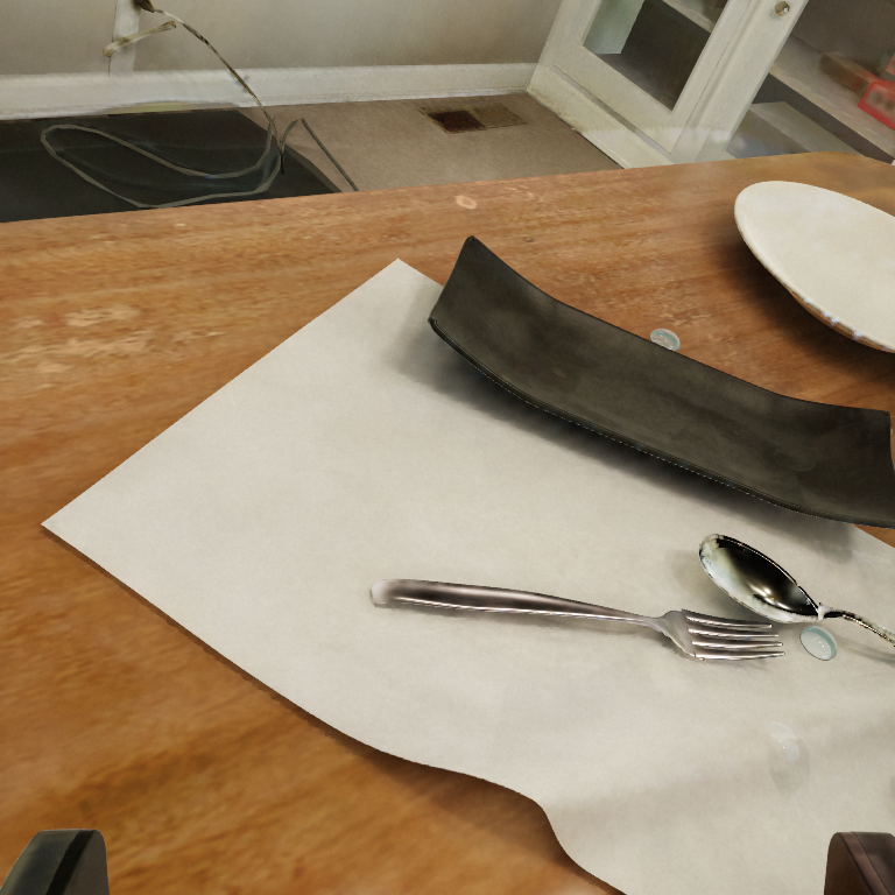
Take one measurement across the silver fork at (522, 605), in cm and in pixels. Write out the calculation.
Real size ≈ 17.8 cm
Opposite edges: (375, 581), (771, 647)
Apparent size = sqrt((771 - 375)^2 + (647 - 581)^2) = 401 px
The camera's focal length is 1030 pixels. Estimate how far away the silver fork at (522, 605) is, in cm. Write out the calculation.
Depth = focal length * real size / apparent size = 1030 * 17.8 / 401 = 45.7 cm
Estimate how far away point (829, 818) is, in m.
0.405
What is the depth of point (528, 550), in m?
0.459
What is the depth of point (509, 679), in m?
0.404
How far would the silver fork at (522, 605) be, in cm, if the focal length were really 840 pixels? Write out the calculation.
Depth = focal length * real size / apparent size = 840 * 17.8 / 401 = 37.3 cm
